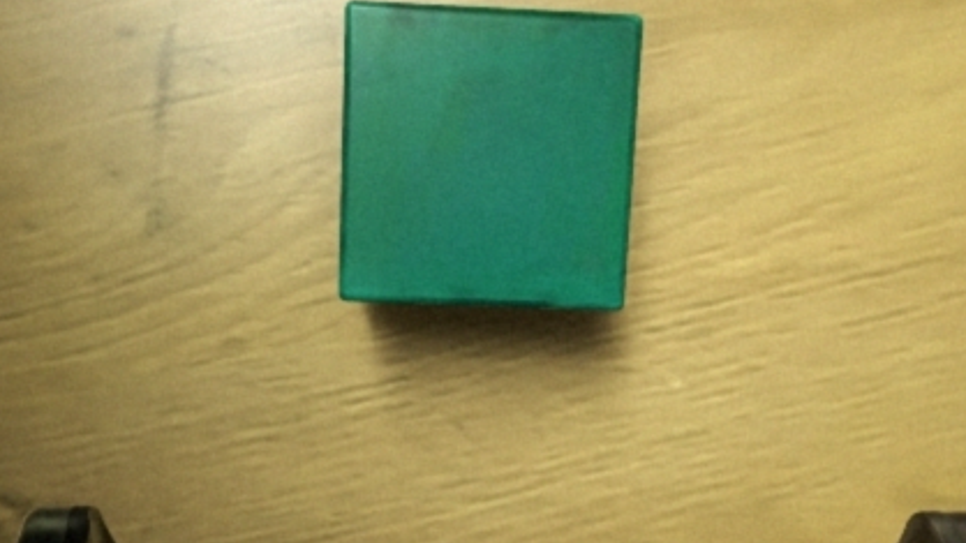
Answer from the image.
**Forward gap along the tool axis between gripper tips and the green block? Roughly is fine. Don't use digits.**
Seven centimetres.

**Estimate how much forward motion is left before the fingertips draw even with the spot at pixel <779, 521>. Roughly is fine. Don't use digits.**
Seven centimetres.

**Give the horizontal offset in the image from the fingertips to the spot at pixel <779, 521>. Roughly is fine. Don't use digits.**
Right seven centimetres.

